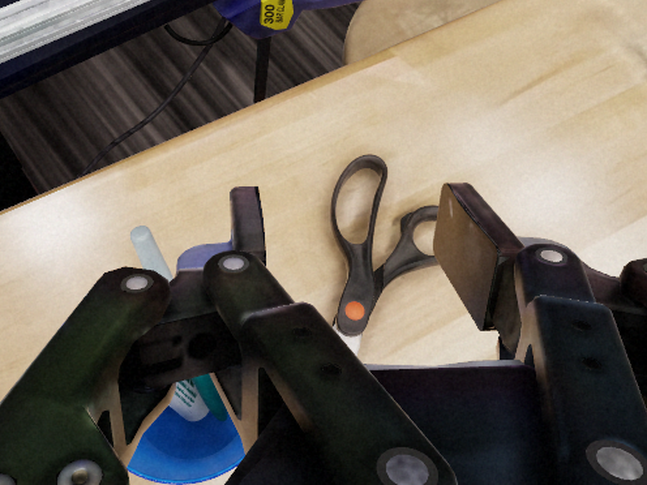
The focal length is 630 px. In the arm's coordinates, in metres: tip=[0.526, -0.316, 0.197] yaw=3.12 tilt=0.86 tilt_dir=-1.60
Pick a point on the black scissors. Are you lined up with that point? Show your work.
Black scissors: at (361, 292)
Going straight down, the gripper lands at: (280, 348)
Offset right in the picture ≈ 0.046 m
Offset up in the picture ≈ 0.028 m
Picture right, in the arm's axes = (cos(yaw), sin(yaw)) = (cos(3.12), sin(3.12)) = (-1.000, 0.022)
Picture up, in the arm's axes = (-sin(yaw), cos(yaw)) = (-0.022, -1.000)
Move = offset right · picture right + offset up · picture up = 0.046 · (-1.000, 0.022) + 0.028 · (-0.022, -1.000) = (-0.047, -0.027) m
New position = tip + move = (0.526, -0.316) + (-0.047, -0.027) = (0.479, -0.343) m
Length of the move = √((-0.047)² + (-0.027)²) = 0.054 m
Lined up (within 0.02 m)? 0.054 ≥ 0.02, so no
